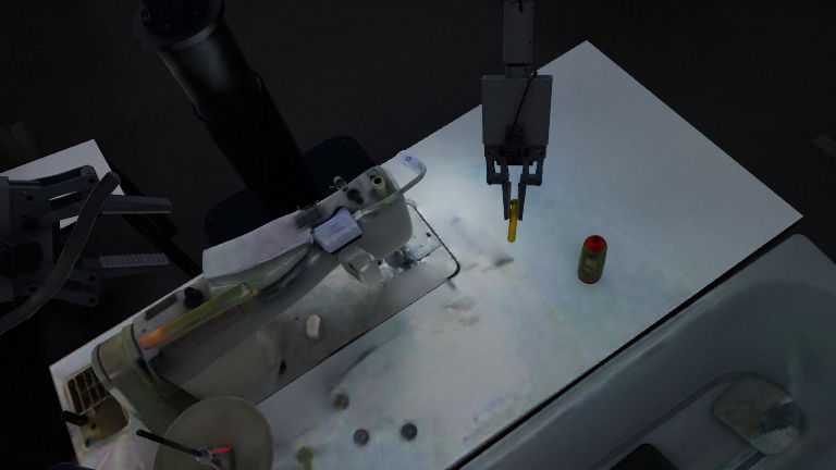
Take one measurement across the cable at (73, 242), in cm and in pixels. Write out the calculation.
True span ≈ 10.1 cm
Opposite edges: (14, 326), (119, 178)
Span in the image = √((119 - 14)² + (326 - 178)²) = 181 px
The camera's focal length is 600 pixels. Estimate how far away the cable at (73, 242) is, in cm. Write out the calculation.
Distance from the camera = focal length · true span / span in the image = 600 · 10.1 / 181 = 33.5 cm
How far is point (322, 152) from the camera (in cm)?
184.8
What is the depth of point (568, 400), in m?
0.90
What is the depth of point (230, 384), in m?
0.94
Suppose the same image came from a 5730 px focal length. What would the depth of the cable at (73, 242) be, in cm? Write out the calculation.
Distance from the camera = focal length · true span / span in the image = 5730 · 10.1 / 181 = 319.7 cm
